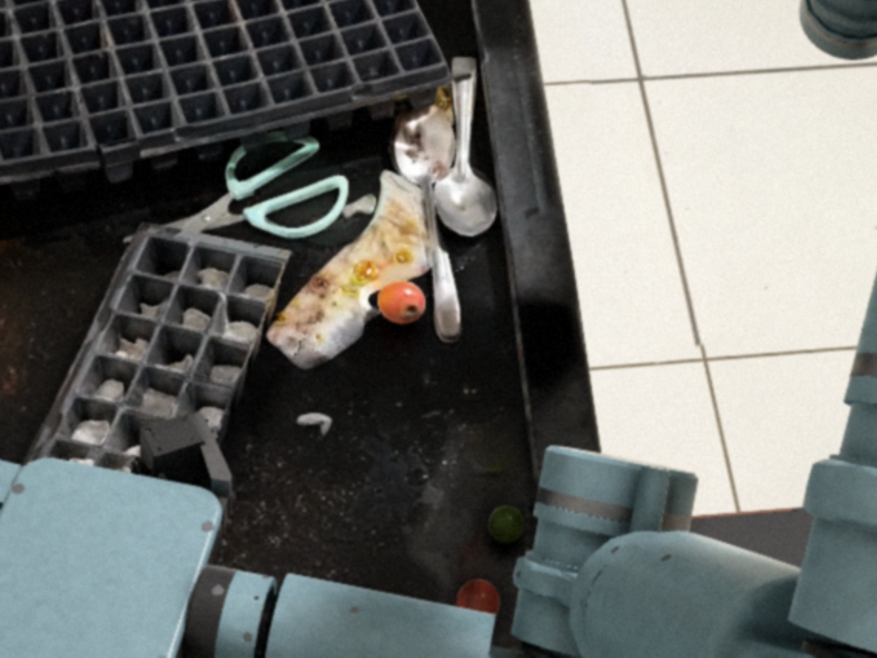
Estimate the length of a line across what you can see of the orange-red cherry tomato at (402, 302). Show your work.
Real size ≈ 2.6 cm
Edges: (377, 302), (425, 302)
Size in the image = 425 - 377 = 48 px
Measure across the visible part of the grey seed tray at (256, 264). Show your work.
Real size ≈ 8.8 cm
Edges: (89, 326), (238, 398)
Size in the image = sqrt((238 - 89)^2 + (398 - 326)^2) = 165 px
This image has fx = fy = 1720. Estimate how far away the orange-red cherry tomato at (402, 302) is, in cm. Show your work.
Distance = focal length * real size / size in the image = 1720 * 2.6 / 48 = 93.2 cm
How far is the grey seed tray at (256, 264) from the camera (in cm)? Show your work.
Distance = focal length * real size / size in the image = 1720 * 8.8 / 165 = 91.7 cm
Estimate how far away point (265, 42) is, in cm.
105.5
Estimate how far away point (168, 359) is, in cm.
93.2
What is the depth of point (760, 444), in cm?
191.1
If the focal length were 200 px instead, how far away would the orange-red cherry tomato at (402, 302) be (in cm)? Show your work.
Distance = focal length * real size / size in the image = 200 * 2.6 / 48 = 10.8 cm
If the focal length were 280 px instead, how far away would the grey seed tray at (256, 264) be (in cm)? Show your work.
Distance = focal length * real size / size in the image = 280 * 8.8 / 165 = 14.9 cm
